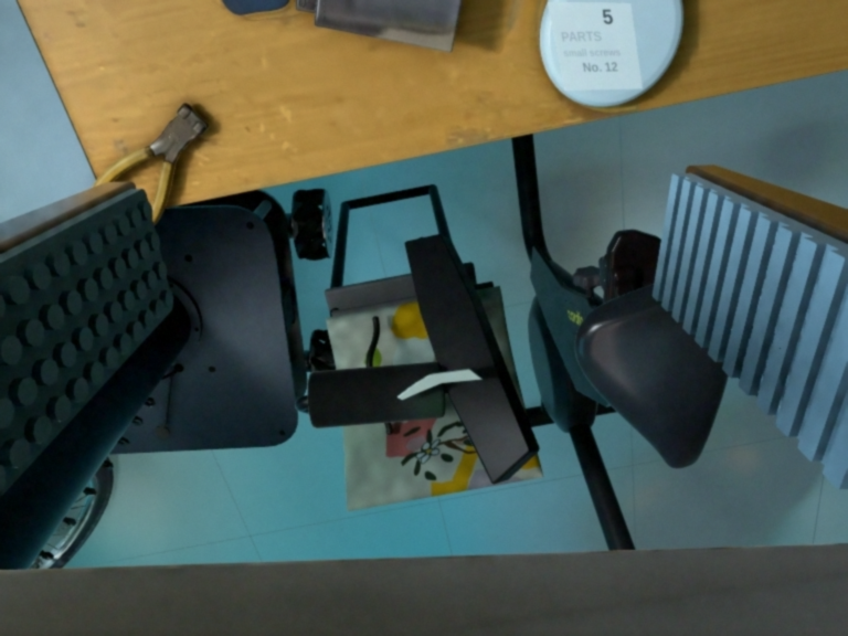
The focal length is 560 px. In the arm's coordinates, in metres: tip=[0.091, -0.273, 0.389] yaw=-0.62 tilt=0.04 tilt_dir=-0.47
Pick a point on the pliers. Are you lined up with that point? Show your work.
Pliers: at (166, 145)
Where the gripper would land: (397, 101)
Gap right in the picture: about -0.152 m
Gap up in the picture: about -0.023 m
Picture right, in the arm's axes = (cos(yaw), sin(yaw)) = (cos(-0.62), sin(-0.62)) = (0.814, -0.581)
Picture up, in the arm's axes = (-sin(yaw), cos(yaw)) = (0.581, 0.814)
Move = gap right * picture right + gap up * picture up = -0.152 * (0.814, -0.581) + (-0.023) * (0.581, 0.814) = (-0.137, 0.070) m
New position = tip + move = (0.091, -0.273) + (-0.137, 0.070) = (-0.046, -0.203) m
Length of the move = sqrt((-0.137)^2 + 0.070^2) = 0.154 m
Lined up (within 0.02 m)? 0.154 >= 0.02, so no
